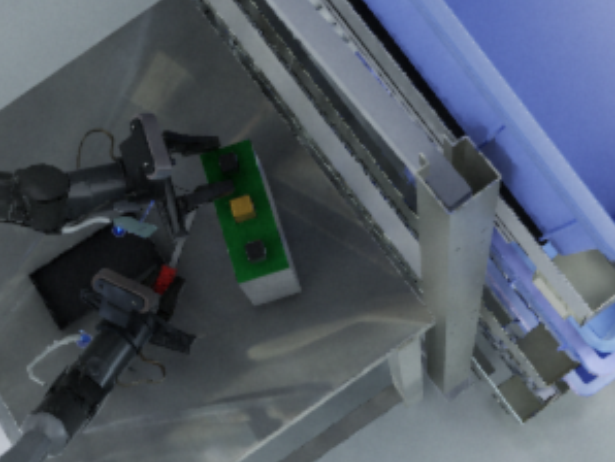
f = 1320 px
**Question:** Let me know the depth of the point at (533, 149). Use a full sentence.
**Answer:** The estimated depth of the point at (533, 149) from the camera is 1.06 m.

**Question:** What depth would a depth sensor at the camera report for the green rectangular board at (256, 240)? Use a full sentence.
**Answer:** The green rectangular board at (256, 240) is at a depth of 1.60 m.

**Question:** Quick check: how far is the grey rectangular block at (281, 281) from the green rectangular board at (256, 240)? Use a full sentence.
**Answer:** Between the grey rectangular block at (281, 281) and the green rectangular board at (256, 240), the distance is 0.10 m.

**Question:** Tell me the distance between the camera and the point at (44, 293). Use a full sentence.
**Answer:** As far as I can tell, the point at (44, 293) is 1.79 m from the camera.

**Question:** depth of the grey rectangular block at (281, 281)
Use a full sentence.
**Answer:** The distance from the camera to the grey rectangular block at (281, 281) is 1.67 m.

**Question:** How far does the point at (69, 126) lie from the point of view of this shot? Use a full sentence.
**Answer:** From the lens, the point at (69, 126) is about 1.85 m away.

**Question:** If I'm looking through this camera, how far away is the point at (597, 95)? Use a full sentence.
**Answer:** Measured from the camera, the point at (597, 95) is 1.25 m away.

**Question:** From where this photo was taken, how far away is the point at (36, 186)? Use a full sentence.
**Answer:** Seen from the camera, the point at (36, 186) lies at a depth of 1.50 m.

